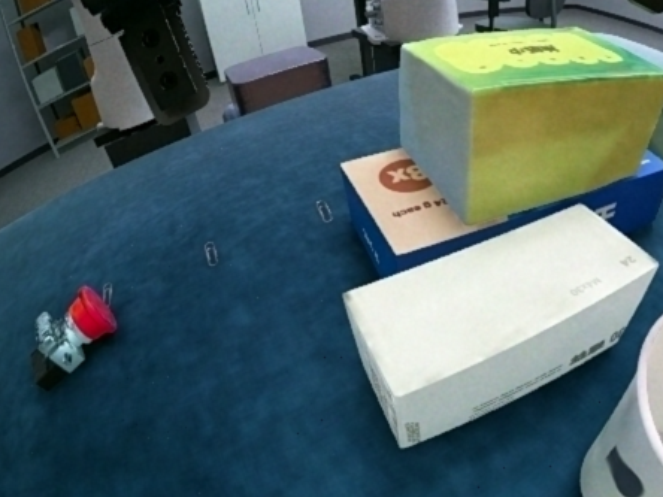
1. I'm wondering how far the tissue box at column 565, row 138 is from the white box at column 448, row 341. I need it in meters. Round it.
0.11
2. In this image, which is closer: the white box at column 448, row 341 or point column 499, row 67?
white box at column 448, row 341
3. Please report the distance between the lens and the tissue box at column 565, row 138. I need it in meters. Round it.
0.16
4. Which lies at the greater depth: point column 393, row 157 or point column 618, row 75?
point column 393, row 157
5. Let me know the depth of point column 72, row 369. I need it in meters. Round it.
0.23
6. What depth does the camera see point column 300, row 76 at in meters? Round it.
0.62
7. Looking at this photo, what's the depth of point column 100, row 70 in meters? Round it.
0.49
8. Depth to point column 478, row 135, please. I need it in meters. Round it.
0.15
